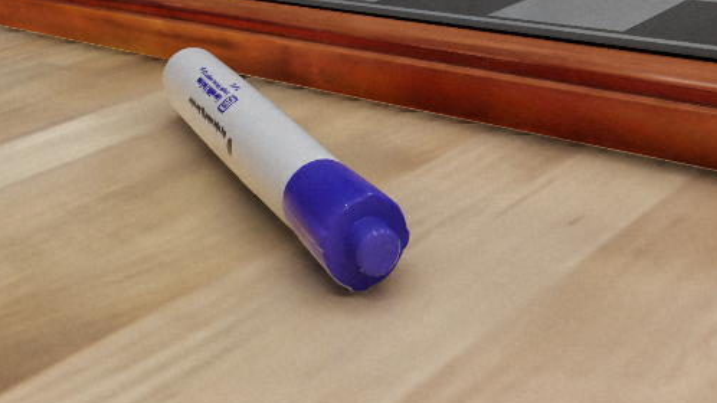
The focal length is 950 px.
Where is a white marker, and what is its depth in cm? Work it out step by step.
Location: (232, 128)
Opposite edges: (219, 156), (268, 100)
Size in the image = sqrt((268 - 219)**2 + (156 - 100)**2) = 74 px
Physical size ~ 1.8 cm
Distance = focal length * physical size / size in the image = 950 * 1.8 / 74 = 23.1 cm
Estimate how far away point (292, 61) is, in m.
0.283
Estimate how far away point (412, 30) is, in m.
0.263
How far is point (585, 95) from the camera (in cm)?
22.4
